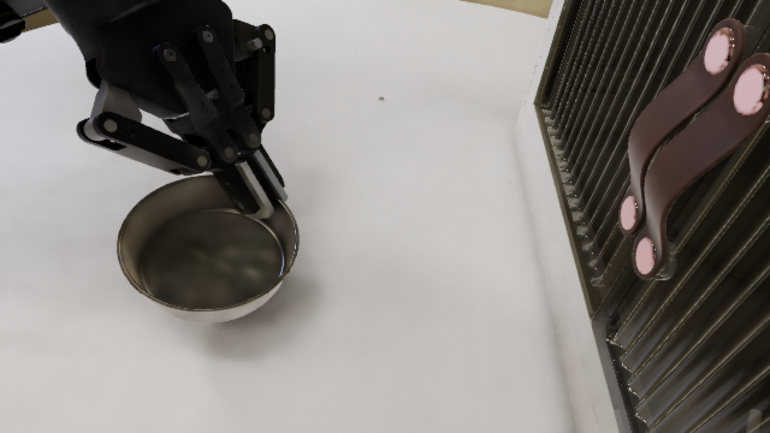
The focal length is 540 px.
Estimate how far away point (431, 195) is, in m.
0.397
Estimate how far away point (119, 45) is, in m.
0.251
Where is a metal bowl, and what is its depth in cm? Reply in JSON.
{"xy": [237, 254], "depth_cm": 31.5}
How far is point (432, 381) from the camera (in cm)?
29.1
